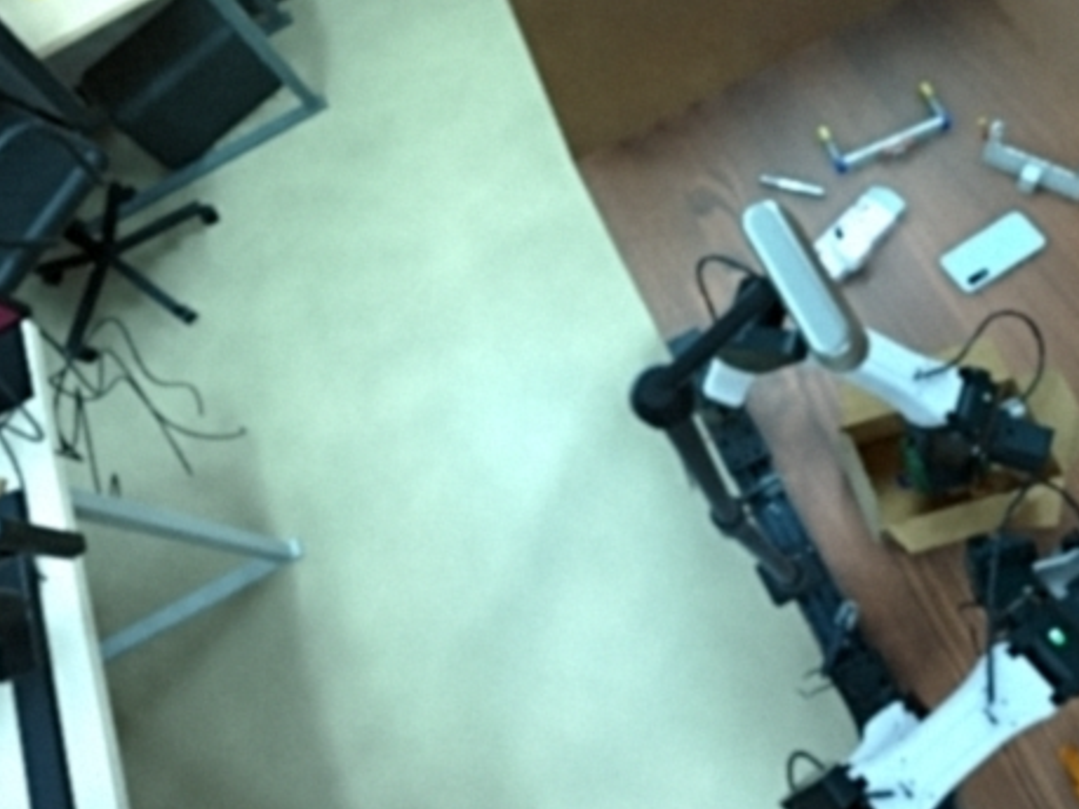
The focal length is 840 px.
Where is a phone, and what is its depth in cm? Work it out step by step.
Pixel: (1000, 238)
Edges: (952, 278), (1031, 226)
Size in the image = sqrt((1031 - 952)^2 + (278 - 226)^2) = 95 px
Real size: about 14.9 cm
Depth = focal length * real size / size in the image = 840 * 14.9 / 95 = 131.7 cm
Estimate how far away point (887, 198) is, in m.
1.353
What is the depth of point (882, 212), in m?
1.346
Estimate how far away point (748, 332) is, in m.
0.872
